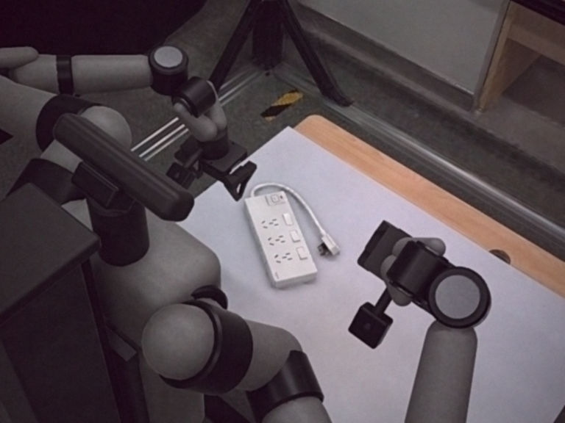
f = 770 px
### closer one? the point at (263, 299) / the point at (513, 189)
It looks like the point at (263, 299) is nearer.

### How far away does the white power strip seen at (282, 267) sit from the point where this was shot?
The camera is 1.46 m from the white power strip seen at (282, 267).

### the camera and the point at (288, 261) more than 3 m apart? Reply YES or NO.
NO

